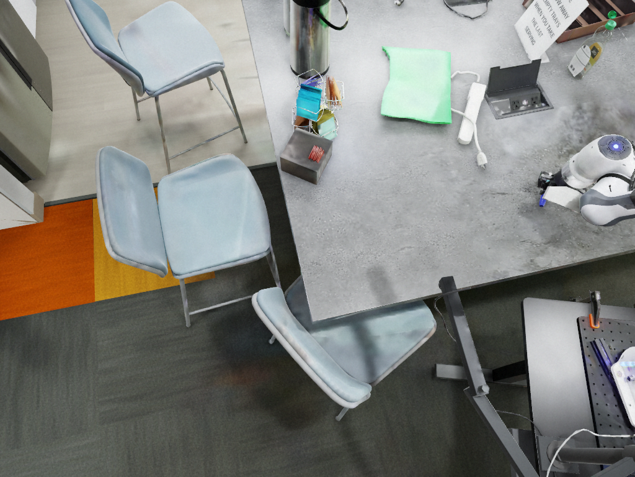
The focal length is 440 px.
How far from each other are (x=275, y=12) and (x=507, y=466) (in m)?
2.199

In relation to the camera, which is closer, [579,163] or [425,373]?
[579,163]

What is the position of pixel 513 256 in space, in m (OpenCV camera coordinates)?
(0.601, 0.054, 1.338)

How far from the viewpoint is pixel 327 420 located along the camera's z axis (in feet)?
6.680

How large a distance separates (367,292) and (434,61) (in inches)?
36.15

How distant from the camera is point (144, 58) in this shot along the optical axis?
2.101m

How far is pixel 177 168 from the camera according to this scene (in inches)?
100.83

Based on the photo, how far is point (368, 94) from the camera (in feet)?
5.176

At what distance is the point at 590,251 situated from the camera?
1.352 metres

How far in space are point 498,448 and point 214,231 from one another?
161.4 centimetres

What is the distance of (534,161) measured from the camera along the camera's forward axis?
4.860 feet

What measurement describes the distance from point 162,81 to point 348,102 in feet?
3.232

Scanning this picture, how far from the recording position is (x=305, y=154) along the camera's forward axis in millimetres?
1368

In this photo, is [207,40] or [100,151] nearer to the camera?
[100,151]

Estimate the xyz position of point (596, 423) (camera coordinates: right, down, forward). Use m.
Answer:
(0.731, 0.485, 1.145)

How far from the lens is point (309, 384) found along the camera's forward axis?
2098 millimetres
